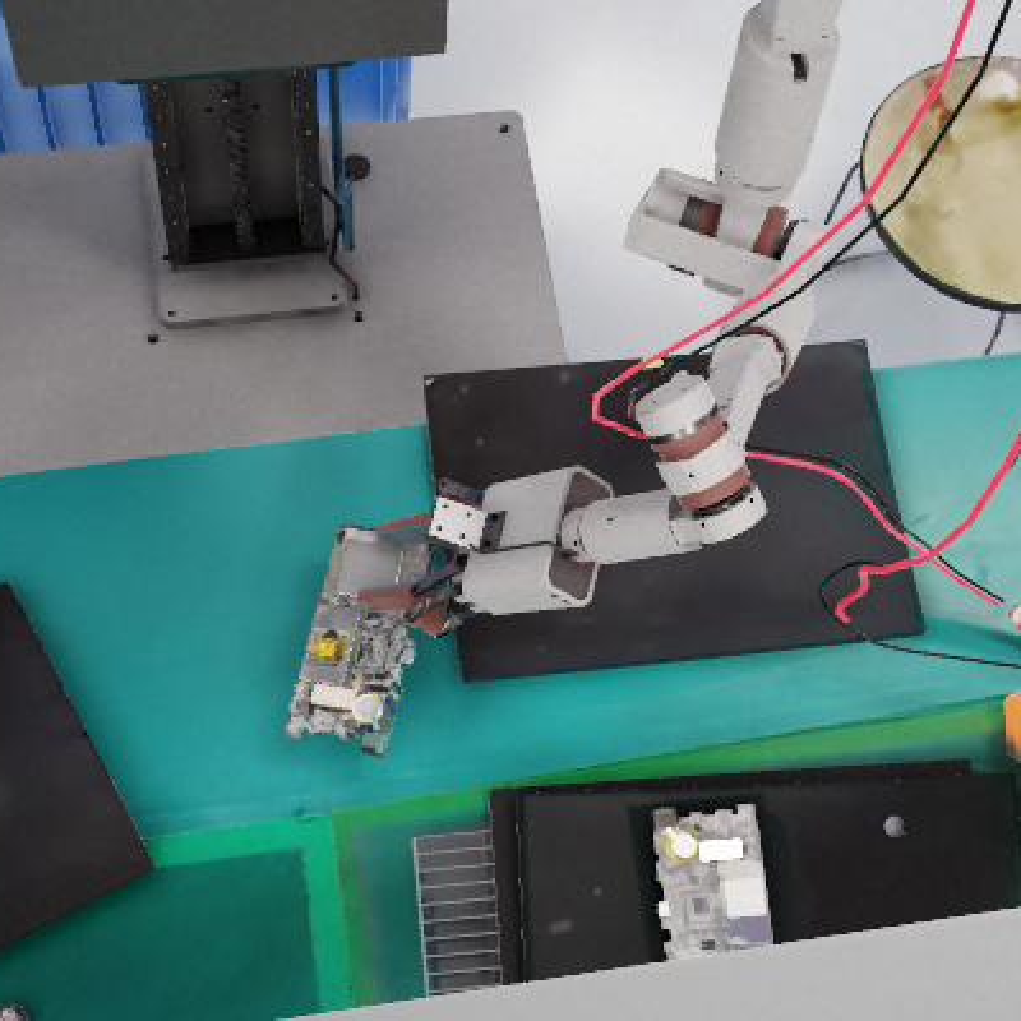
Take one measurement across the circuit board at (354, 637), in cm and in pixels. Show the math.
True size ≈ 7.5 cm
Endpoints: (311, 626), (415, 654)
Size in pixels = √((415 - 311)² + (654 - 626)²) = 108 px
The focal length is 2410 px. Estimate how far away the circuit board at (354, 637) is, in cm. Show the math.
Distance from the camera = focal length × true size / size in pixels = 2410 × 7.5 / 108 = 167.4 cm
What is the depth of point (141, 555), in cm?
173.1
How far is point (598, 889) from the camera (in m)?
1.618
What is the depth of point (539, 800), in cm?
164.0
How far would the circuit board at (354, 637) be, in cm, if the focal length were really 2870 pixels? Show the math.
Distance from the camera = focal length × true size / size in pixels = 2870 × 7.5 / 108 = 199.3 cm
